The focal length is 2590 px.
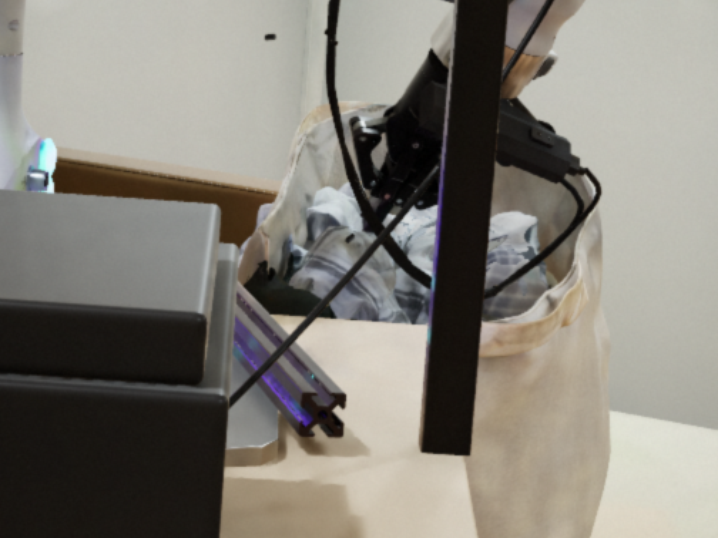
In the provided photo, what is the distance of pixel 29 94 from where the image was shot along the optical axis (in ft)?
12.637

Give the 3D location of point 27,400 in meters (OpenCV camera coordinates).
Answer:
(-0.121, 0.048, 0.942)

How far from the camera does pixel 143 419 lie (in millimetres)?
945

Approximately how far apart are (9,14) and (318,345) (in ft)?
0.993

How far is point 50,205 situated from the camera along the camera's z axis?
3.891ft

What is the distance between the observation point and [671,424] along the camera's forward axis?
10.043 ft

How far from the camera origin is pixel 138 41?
161.17 inches

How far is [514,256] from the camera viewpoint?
225.0 cm

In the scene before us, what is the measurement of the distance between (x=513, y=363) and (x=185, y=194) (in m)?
1.104

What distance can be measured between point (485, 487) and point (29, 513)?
1.148 m

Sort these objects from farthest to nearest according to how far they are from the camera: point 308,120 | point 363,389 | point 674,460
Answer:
point 674,460 → point 308,120 → point 363,389

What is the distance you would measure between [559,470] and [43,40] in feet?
6.253

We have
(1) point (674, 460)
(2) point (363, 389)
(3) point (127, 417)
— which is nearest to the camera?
(3) point (127, 417)

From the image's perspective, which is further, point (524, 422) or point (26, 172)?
point (524, 422)

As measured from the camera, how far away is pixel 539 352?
2.034 m

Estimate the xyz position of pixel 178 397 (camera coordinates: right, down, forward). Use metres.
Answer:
(-0.066, 0.047, 0.945)

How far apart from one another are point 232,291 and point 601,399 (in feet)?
3.547

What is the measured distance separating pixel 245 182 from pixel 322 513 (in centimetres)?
178.4

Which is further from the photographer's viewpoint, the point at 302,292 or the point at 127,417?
the point at 302,292

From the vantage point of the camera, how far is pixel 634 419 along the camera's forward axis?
10.094 ft

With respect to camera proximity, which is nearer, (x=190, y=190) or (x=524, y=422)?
(x=524, y=422)

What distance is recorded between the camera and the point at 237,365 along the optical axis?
1.588 m

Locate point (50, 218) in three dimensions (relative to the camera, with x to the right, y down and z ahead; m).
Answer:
(-0.137, -0.022, 1.148)
